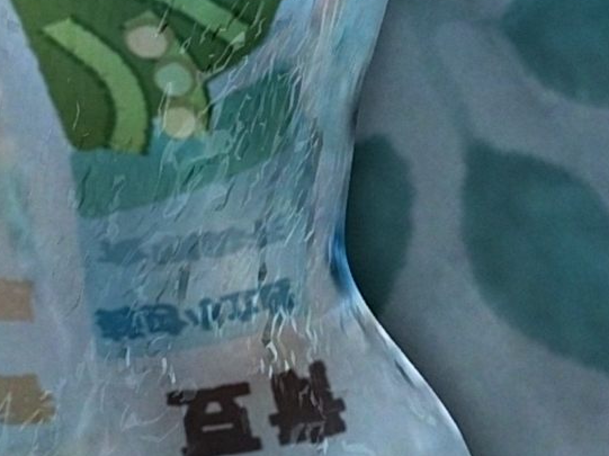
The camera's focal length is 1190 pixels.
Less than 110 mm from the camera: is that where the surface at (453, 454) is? No
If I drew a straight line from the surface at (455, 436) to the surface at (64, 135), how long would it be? Roughly 79 mm.
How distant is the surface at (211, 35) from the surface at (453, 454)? Roughly 78 mm.
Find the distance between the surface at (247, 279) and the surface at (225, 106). 27 mm
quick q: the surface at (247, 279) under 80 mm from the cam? No
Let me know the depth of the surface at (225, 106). It's roughly 173 mm from the lens.
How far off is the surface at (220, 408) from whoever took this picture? About 185 mm.
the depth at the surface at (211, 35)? That's 171 mm.
